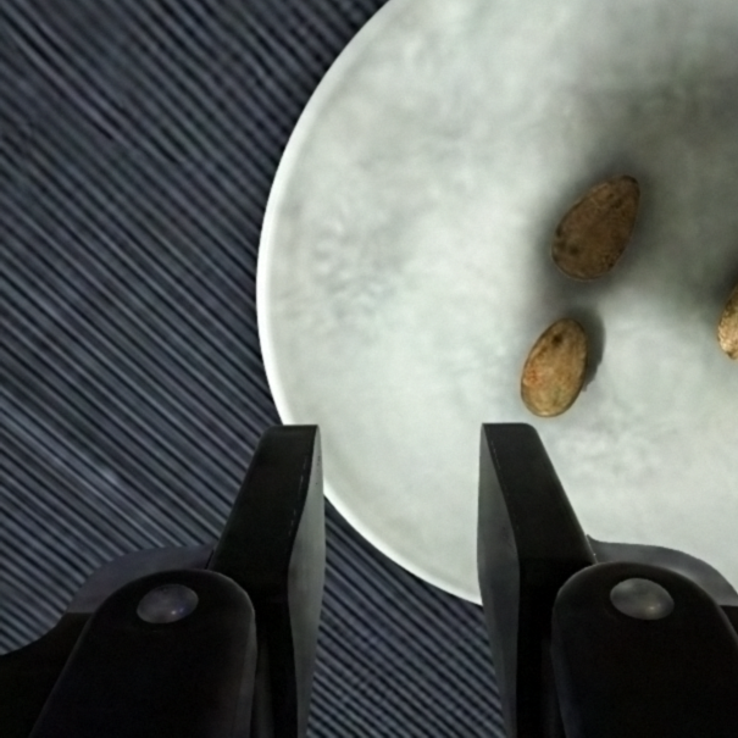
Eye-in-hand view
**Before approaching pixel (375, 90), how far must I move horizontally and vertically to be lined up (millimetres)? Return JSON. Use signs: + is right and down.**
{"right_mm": -4, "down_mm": -51}

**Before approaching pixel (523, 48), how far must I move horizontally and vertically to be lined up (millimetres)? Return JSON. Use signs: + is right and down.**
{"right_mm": 22, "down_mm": -58}

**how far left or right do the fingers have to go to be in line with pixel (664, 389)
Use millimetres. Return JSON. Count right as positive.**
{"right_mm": 55}

